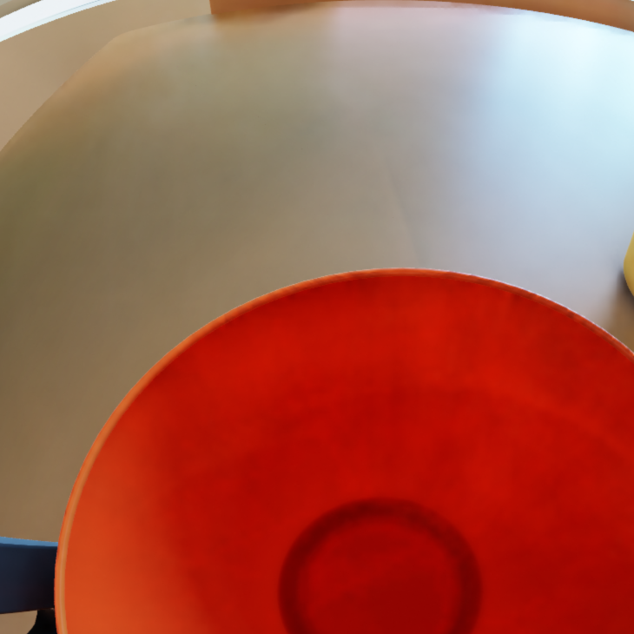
Q1. Is point (588,144) set back farther from the camera than point (326,402)? True or false?
A1. true

Q2. Roughly how far is point (13,405) from point (292,160) in the actual scene? Report lengths in inches. Number only.
A2. 7.4

Q3. What's the spatial distance between point (588,144) and point (326,402)? Report lengths in inches. Number only.
A3. 10.9

Q4. Say the depth of point (349,605). Report lengths in inches. Number only.
A4. 3.9

Q5. Does point (292,160) appear deeper in the image than point (465,613)? True or false?
A5. true

Q6. I want to know how far point (13,405) is from the camera. Report lengths in inches. Number only.
A6. 5.7

Q7. Guess how far point (536,286) is from the lens. Report lengths in inches. Number only.
A7. 6.5

